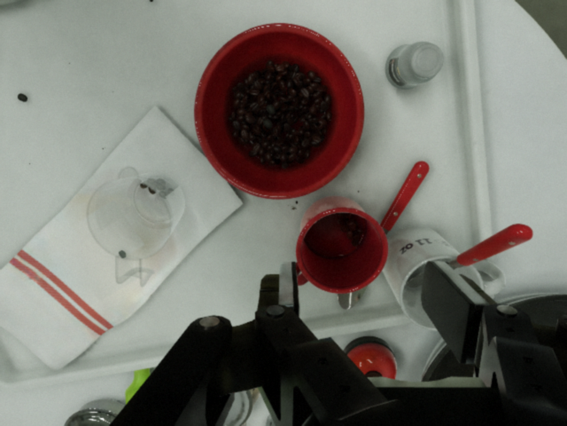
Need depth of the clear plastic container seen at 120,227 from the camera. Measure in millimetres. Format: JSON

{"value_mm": 427}

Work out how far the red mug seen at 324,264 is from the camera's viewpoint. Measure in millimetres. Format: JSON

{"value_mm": 455}

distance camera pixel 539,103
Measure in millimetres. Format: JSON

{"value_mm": 427}

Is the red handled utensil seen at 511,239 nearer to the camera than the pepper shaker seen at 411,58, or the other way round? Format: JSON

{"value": "red handled utensil"}

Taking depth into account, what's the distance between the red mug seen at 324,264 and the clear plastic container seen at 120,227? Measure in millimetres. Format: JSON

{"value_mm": 230}

